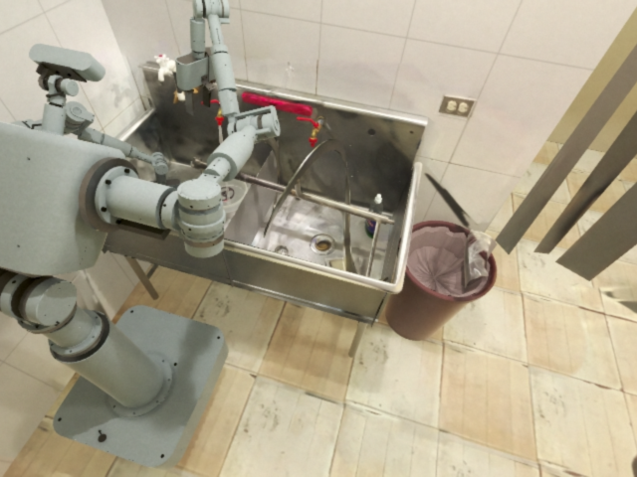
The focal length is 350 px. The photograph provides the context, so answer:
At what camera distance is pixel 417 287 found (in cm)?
150.4

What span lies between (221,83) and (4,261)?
669 millimetres

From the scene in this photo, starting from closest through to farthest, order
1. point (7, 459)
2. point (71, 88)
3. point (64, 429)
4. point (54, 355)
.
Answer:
point (71, 88) → point (54, 355) → point (64, 429) → point (7, 459)

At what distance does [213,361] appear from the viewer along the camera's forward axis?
4.873 ft

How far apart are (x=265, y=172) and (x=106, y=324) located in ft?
2.801

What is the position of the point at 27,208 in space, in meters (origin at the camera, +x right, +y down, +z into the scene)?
(-0.587, -0.061, 0.698)

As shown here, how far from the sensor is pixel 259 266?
1328mm

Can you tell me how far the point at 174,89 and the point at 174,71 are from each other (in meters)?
0.180

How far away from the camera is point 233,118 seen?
1009 millimetres

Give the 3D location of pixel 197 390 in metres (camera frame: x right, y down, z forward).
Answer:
(-0.491, 0.617, 1.412)

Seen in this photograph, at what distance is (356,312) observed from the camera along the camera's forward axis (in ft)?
4.661

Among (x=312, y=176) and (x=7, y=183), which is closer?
(x=7, y=183)

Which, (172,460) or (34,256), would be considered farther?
(172,460)

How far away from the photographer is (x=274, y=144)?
1470mm

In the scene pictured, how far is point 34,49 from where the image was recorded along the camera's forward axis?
2.498 ft

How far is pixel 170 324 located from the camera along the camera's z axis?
157.5cm

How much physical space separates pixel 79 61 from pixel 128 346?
849mm
